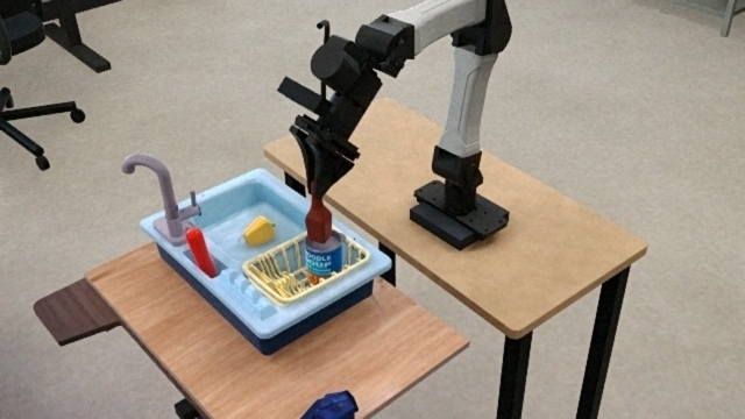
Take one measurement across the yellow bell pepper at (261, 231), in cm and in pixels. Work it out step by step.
True size ~ 5.9 cm
Edge pixels: (248, 245), (271, 222)
Size in the image = sqrt((271 - 248)**2 + (245 - 222)**2) = 33 px
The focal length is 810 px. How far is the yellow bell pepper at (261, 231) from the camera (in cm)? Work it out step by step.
Distance from the camera = focal length * true size / size in the image = 810 * 5.9 / 33 = 144.8 cm
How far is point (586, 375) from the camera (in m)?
1.775
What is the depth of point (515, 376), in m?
1.487
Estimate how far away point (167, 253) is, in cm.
143.4
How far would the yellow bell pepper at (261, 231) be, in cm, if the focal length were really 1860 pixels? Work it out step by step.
Distance from the camera = focal length * true size / size in the image = 1860 * 5.9 / 33 = 332.5 cm
